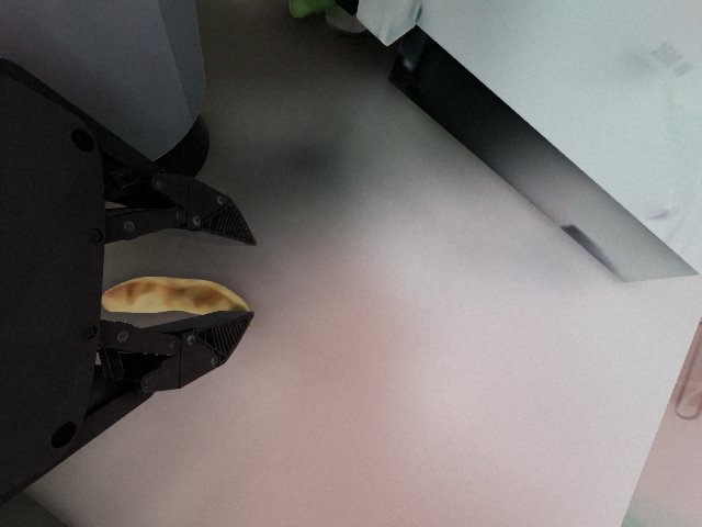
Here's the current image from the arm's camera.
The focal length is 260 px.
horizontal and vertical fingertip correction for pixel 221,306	left by 2.4 cm and down by 2.3 cm
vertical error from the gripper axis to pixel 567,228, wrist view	up by 6.0 cm
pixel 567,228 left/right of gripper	right
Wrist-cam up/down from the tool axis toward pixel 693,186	up
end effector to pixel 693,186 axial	1.9 cm
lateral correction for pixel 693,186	right
